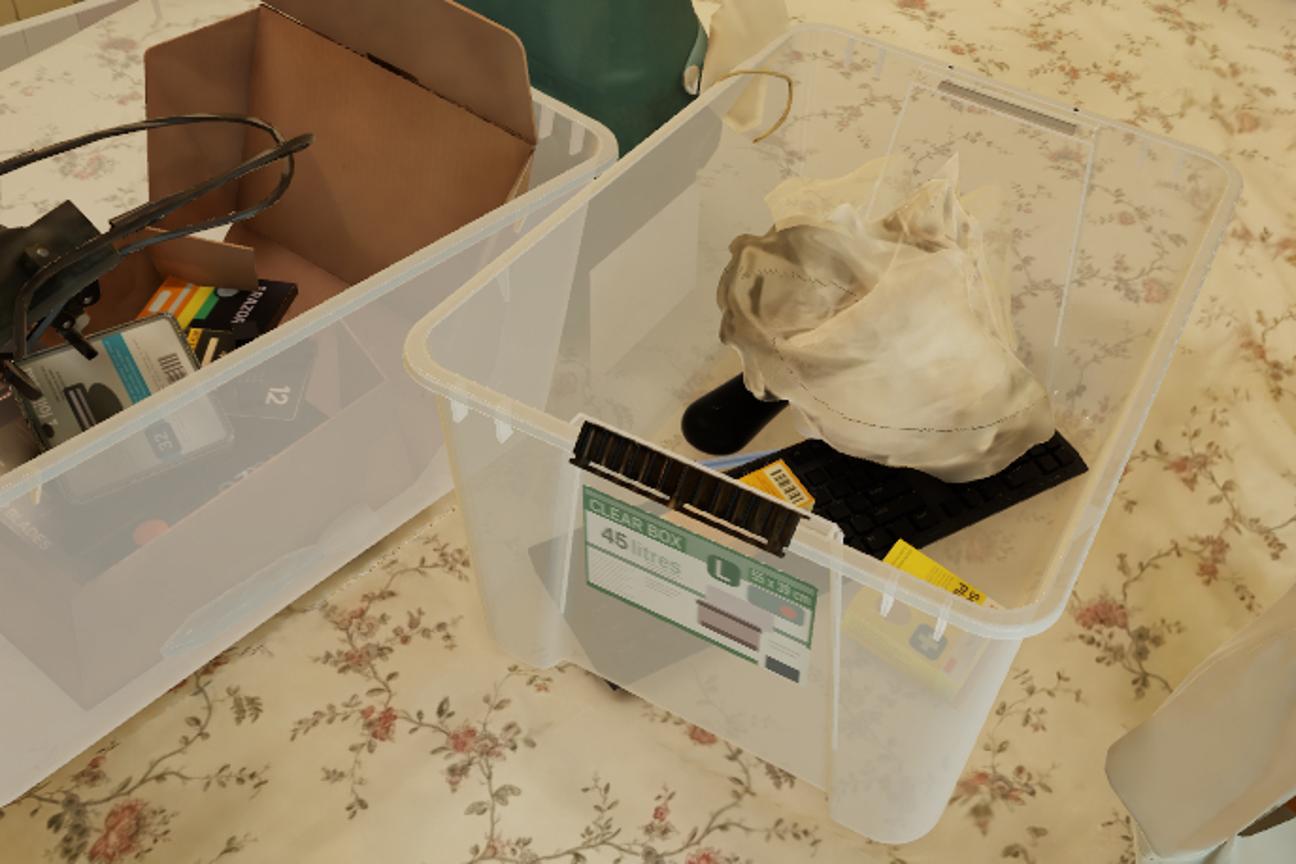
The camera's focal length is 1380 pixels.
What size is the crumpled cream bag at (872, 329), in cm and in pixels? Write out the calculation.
Actual size ~ 22.1 cm
Opposite edges: (741, 356), (1011, 301)
Size in the image = sqrt((1011 - 741)**2 + (356 - 301)**2) = 276 px
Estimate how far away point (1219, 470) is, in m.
1.109
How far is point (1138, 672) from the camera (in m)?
0.951
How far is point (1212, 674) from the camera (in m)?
0.734
